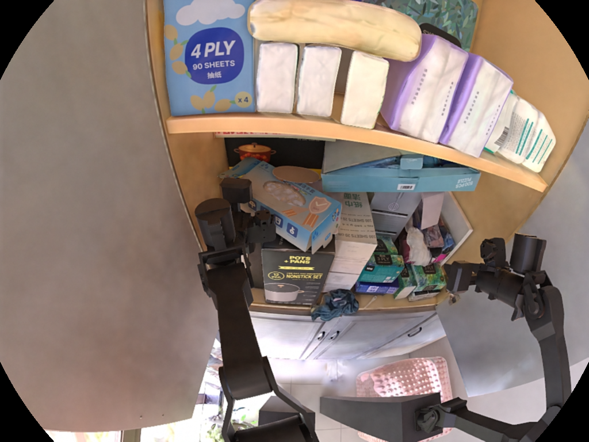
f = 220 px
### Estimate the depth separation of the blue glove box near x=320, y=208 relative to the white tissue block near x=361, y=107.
23.4 cm

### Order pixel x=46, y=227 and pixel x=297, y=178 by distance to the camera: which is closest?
pixel x=46, y=227

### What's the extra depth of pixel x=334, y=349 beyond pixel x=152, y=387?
91.8 cm

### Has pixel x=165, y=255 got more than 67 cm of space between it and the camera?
nope

